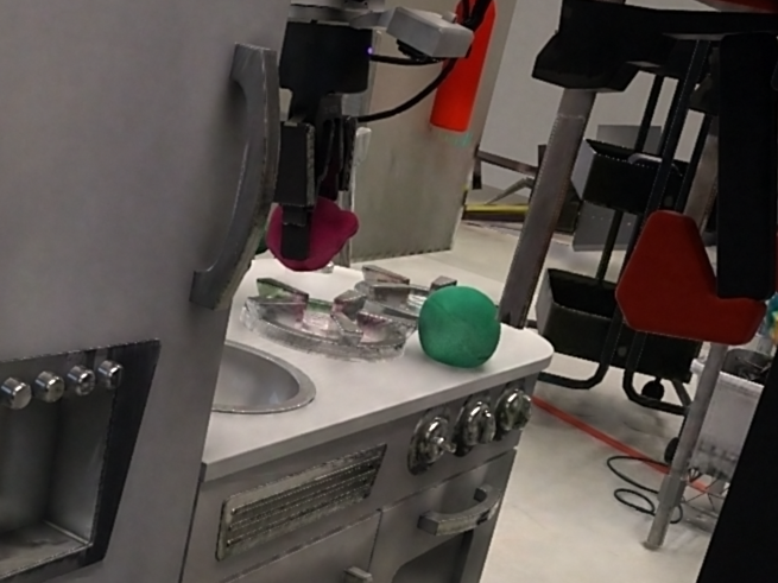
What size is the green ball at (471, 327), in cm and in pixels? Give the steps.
True size ≈ 6.5 cm
Endpoints: (418, 327), (500, 327)
Size in the image = 500 - 418 = 82 px
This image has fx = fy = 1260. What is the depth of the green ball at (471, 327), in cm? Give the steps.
Distance from the camera = focal length × true size / size in the image = 1260 × 6.5 / 82 = 99.9 cm
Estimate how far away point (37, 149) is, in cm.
49.5
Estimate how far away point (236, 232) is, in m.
0.593
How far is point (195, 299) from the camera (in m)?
0.613
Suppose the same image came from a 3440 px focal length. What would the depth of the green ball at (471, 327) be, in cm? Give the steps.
Distance from the camera = focal length × true size / size in the image = 3440 × 6.5 / 82 = 272.7 cm
